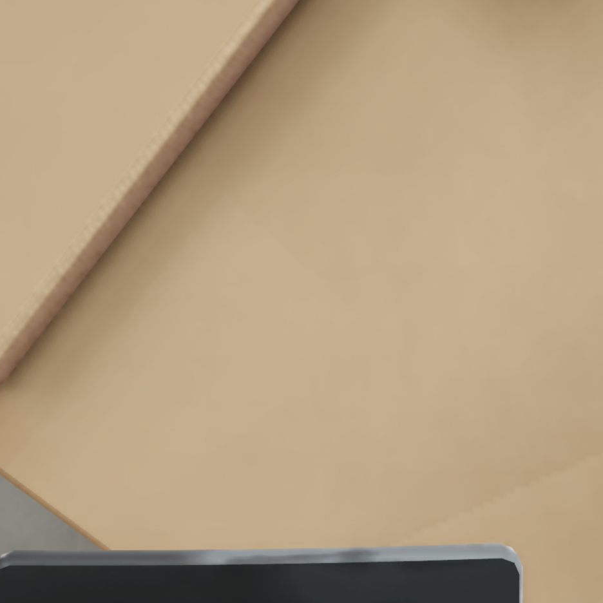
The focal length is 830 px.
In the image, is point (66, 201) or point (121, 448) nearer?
point (66, 201)

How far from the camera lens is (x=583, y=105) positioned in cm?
20.7

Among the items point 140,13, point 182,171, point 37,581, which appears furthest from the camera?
point 182,171

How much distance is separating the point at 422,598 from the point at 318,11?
5.68 inches

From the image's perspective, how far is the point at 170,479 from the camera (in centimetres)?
22.0

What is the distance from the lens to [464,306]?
213 mm

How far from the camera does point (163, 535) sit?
0.222 meters

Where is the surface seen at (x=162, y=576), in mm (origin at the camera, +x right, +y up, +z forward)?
(-18, -37, 109)

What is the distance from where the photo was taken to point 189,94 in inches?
6.97

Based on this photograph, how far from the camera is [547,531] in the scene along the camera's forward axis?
22.2 centimetres

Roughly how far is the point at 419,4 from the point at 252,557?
5.70 inches

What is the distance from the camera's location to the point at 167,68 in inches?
6.93

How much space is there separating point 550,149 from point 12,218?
0.128m

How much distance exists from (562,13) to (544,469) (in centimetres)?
11.5

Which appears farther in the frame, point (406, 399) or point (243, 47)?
point (406, 399)

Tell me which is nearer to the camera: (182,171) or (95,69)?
(95,69)

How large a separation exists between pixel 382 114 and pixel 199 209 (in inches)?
2.00

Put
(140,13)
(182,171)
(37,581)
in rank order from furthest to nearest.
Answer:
(182,171) → (140,13) → (37,581)

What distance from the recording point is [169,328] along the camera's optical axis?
0.214 m

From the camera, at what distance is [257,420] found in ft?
0.713

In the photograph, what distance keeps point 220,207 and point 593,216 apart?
0.094m

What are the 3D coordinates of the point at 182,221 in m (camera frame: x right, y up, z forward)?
(-0.030, 0.020, 0.210)

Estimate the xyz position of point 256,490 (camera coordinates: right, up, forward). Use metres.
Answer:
(-0.012, -0.050, 0.220)
